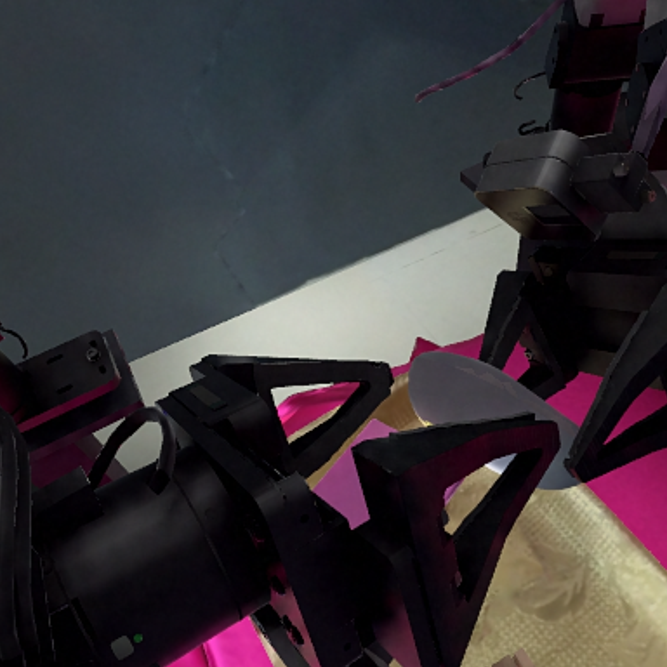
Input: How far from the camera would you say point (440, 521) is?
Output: 14.3 centimeters
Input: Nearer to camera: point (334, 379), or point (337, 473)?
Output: point (334, 379)
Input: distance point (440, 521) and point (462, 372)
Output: 7.5 centimeters
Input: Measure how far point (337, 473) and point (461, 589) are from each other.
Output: 25.4 centimeters
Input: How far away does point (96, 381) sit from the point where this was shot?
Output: 51.9 centimeters
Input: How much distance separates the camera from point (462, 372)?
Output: 20.8 centimeters
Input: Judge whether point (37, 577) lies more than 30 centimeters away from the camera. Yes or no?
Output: no
